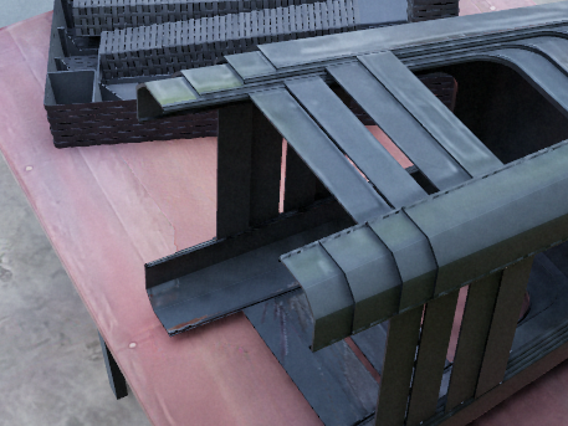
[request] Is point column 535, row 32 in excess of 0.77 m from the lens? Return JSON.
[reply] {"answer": true}
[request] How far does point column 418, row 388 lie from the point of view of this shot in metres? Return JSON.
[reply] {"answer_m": 1.3}
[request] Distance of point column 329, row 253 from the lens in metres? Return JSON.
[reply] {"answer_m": 1.2}
